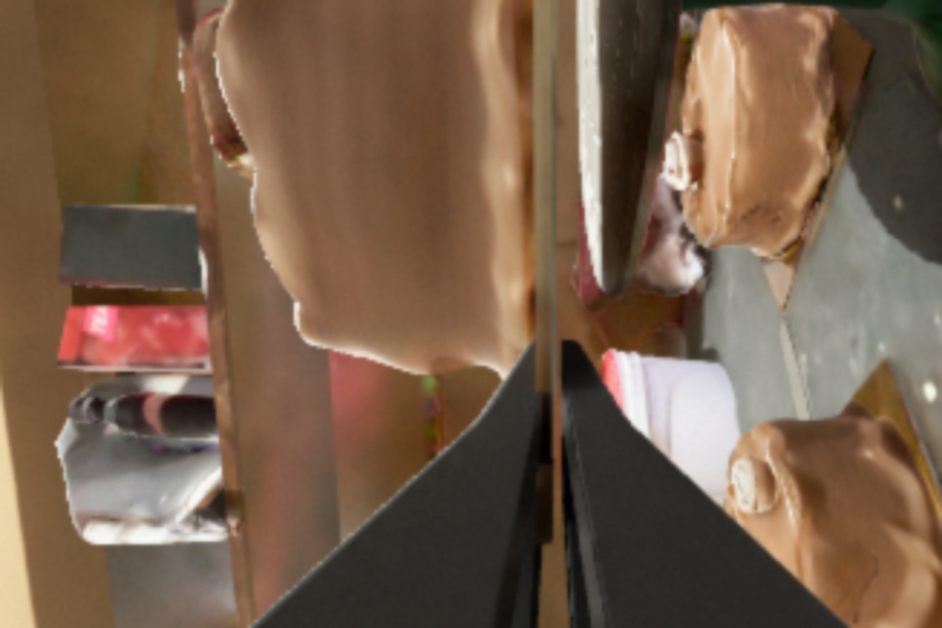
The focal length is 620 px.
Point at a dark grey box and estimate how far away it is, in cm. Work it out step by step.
Location: (145, 240)
Endpoints: (131, 204), (131, 288)
Apparent size = 288 − 204 = 84 px
Real size ≈ 8.3 cm
Depth = focal length × real size / apparent size = 620 × 8.3 / 84 = 61.3 cm
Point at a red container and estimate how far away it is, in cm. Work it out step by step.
Location: (90, 350)
Endpoints: (135, 306), (135, 370)
Apparent size = 370 − 306 = 64 px
Real size ≈ 6.5 cm
Depth = focal length × real size / apparent size = 620 × 6.5 / 64 = 63.0 cm
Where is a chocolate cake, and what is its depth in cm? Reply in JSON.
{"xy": [433, 136], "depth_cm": 11.2}
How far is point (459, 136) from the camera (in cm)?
11.2
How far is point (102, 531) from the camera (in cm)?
60.9
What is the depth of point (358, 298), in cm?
13.1
